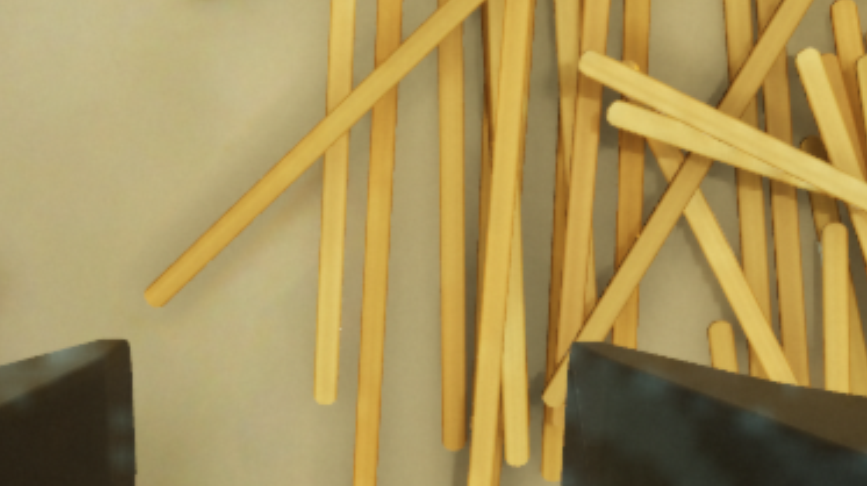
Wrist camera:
Along the approach direction, how far is point [805, 10] past the fingertips?
191mm

How far past the fingertips, in the pointing direction, is point [503, 354]?
185mm

Is point [503, 354] on the gripper's right or left side?
right

Before grasping point [805, 10], does the gripper need to go left? Return a boolean.
false

